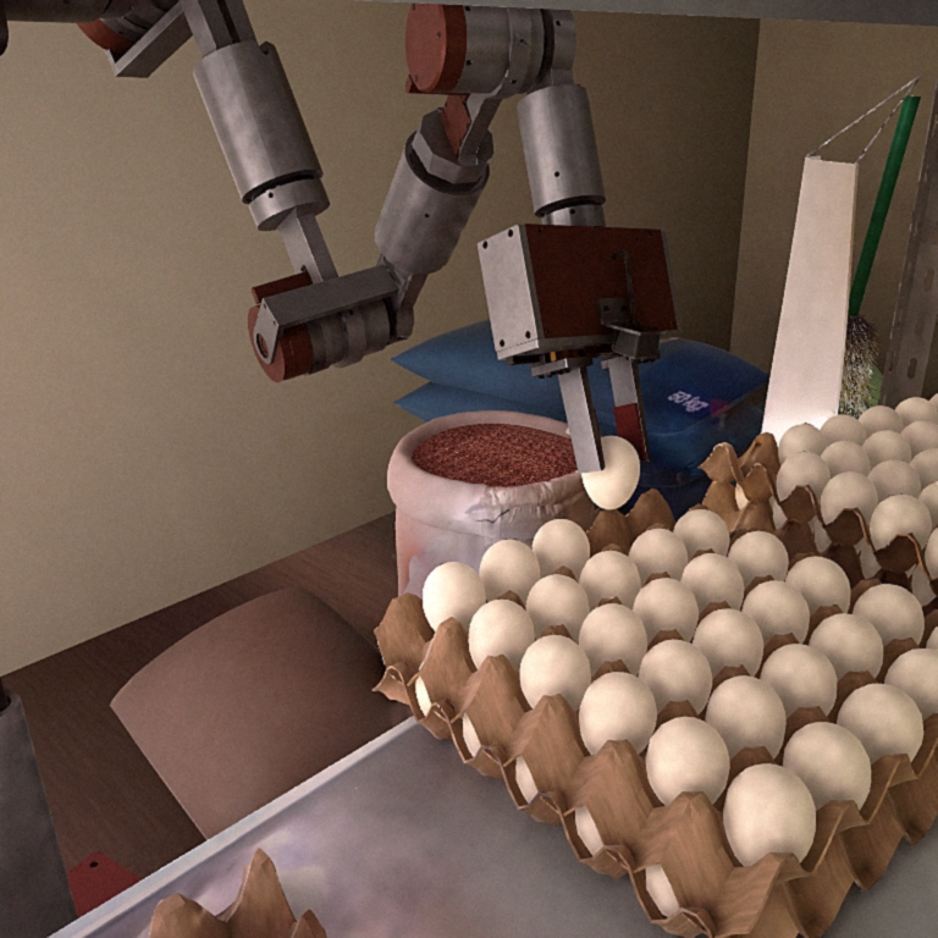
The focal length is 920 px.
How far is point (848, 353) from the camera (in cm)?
103.3
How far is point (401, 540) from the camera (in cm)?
179.0
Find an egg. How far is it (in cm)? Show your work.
Position in the image: (610, 491)
Edge pixels: (596, 504), (629, 443)
Apparent size = √((629 − 596)² + (504 − 443)²) = 69 px
Actual size ≈ 5.0 cm
Distance = focal length × actual size ÷ apparent size = 920 × 5.0 ÷ 69 = 66.7 cm
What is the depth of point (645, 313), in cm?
67.1
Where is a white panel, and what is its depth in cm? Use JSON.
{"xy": [805, 389], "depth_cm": 102.9}
